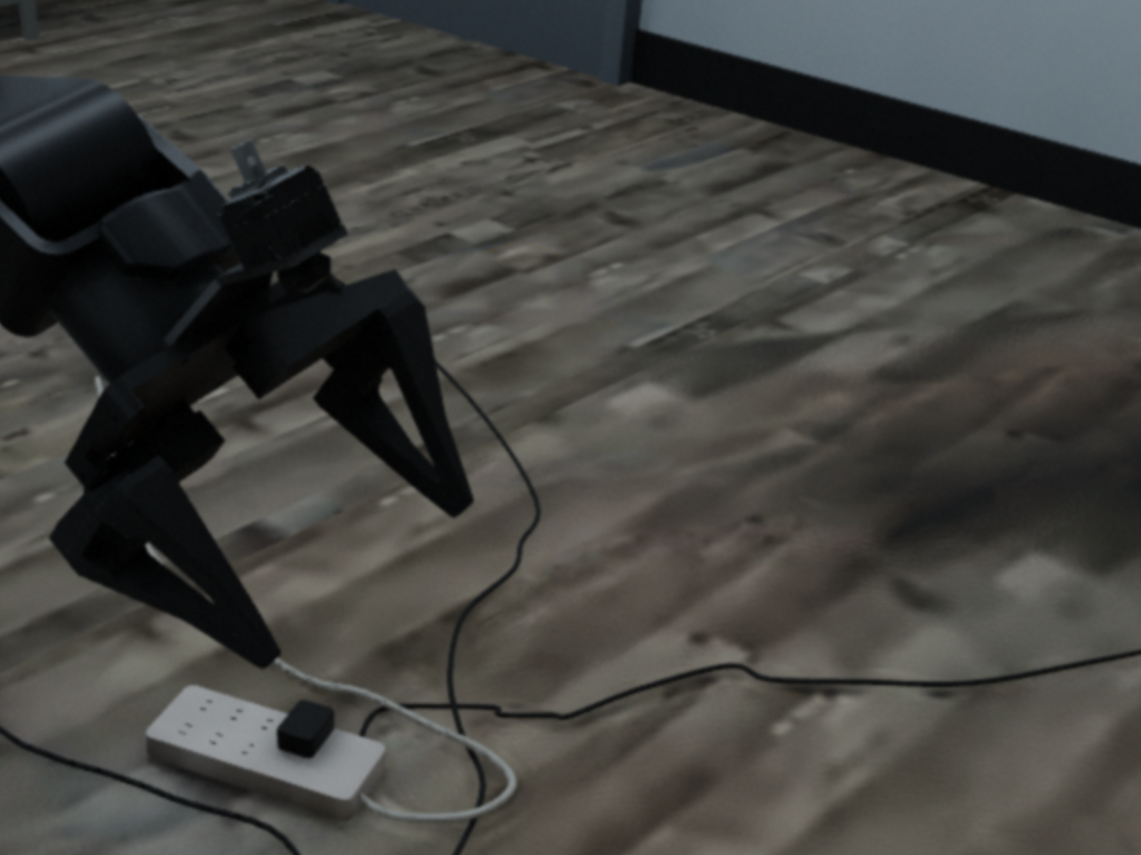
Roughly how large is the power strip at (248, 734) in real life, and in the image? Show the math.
Actual size ≈ 23.2 cm
Edge pixels: (167, 708), (379, 778)
Size in the image = √((379 − 167)² + (778 − 708)²) = 223 px
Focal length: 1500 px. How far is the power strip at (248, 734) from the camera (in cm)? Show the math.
Distance from the camera = focal length × actual size / size in the image = 1500 × 23.2 / 223 = 156.1 cm
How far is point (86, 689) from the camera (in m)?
1.589
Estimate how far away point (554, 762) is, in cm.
150.0
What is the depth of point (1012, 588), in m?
1.756
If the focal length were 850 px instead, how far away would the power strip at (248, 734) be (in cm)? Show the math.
Distance from the camera = focal length × actual size / size in the image = 850 × 23.2 / 223 = 88.4 cm
